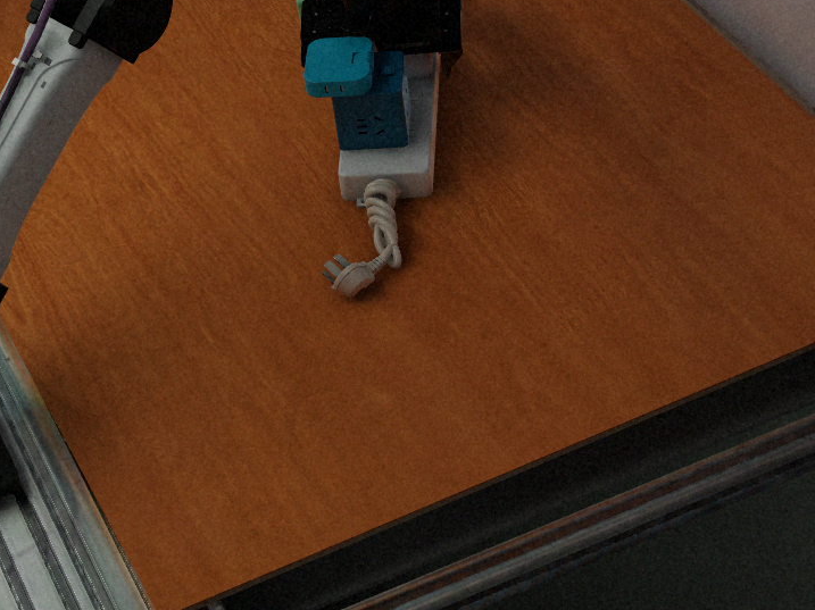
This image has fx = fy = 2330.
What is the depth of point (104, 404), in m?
1.831
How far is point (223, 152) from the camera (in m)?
2.061
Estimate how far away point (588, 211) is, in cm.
192.6
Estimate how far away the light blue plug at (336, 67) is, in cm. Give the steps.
True span ≈ 5.8 cm
Endpoints: (304, 67), (373, 67)
Span in pixels = 373 − 304 = 69 px
Depth = focal length × true span ÷ span in pixels = 2330 × 5.8 ÷ 69 = 195.9 cm
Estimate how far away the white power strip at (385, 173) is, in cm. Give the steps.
True span ≈ 8.0 cm
Endpoints: (338, 166), (433, 181)
Span in pixels = √((433 − 338)² + (181 − 166)²) = 96 px
Depth = focal length × true span ÷ span in pixels = 2330 × 8.0 ÷ 96 = 194.2 cm
